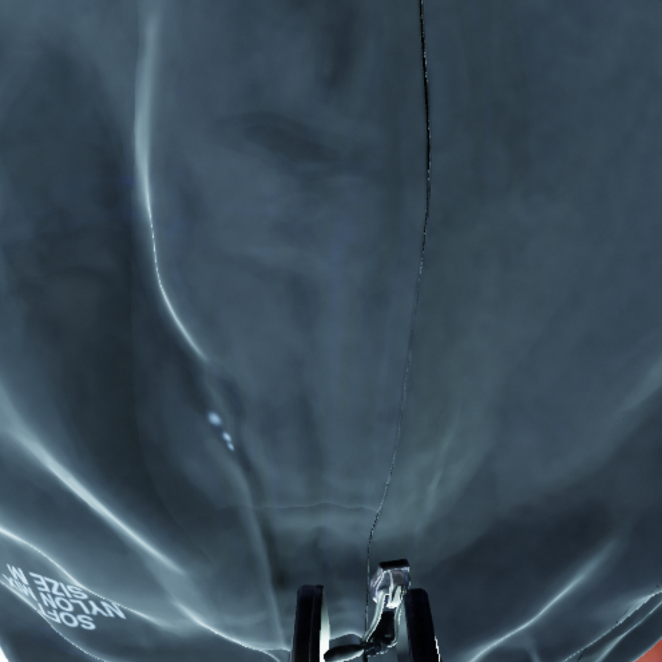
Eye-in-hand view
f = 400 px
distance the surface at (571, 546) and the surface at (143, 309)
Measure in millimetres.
118 mm
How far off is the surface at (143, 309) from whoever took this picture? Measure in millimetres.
66 mm
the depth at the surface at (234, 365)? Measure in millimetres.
63 mm
